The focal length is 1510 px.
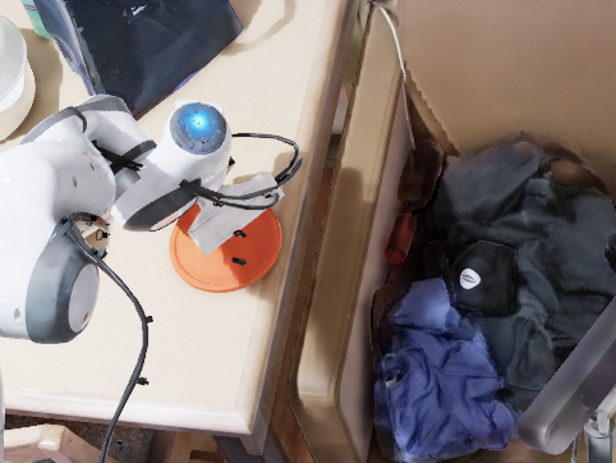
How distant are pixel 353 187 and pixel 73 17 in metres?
0.472

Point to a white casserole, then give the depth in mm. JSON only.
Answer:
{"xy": [1, 119], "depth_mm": 2220}

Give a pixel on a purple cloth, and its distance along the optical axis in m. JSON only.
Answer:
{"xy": [437, 411], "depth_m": 2.155}

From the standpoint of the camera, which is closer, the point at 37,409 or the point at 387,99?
the point at 37,409

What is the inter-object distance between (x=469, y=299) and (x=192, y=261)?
40.7cm

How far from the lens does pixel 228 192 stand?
1.963 meters

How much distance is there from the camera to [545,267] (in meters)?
2.198

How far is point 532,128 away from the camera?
2.341 metres

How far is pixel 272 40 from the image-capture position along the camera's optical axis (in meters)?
2.277

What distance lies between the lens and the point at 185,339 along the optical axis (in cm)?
203.5

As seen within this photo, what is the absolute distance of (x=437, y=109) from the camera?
92.87 inches

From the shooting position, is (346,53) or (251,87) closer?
(251,87)

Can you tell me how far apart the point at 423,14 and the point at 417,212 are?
0.308 m

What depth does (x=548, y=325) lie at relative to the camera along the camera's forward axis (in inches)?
83.99

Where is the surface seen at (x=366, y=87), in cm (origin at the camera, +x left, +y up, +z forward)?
(-8.9, 22.0, 230.1)

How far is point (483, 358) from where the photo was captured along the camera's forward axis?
2.148 metres

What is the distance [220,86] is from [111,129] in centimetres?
45.4

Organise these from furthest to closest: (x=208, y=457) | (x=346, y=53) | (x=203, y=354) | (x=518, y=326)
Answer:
(x=208, y=457) → (x=346, y=53) → (x=518, y=326) → (x=203, y=354)

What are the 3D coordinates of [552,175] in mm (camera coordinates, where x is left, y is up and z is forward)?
(-377, 86, 2314)
